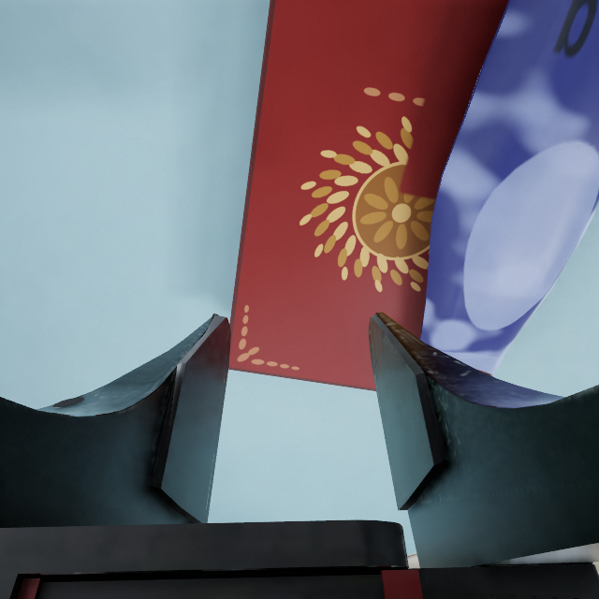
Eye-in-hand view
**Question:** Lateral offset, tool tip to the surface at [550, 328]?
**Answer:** From here, 188 millimeters to the right.

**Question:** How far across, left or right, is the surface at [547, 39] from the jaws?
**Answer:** 91 millimeters to the right, approximately.

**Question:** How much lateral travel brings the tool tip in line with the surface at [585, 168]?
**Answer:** Close to 117 millimeters to the right.

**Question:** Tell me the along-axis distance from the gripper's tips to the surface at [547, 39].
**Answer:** Estimated 76 millimeters.

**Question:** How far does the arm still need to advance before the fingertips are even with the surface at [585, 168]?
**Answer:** Around 54 millimeters forward.

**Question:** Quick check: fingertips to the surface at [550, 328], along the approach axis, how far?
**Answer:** 74 millimeters from the fingertips.

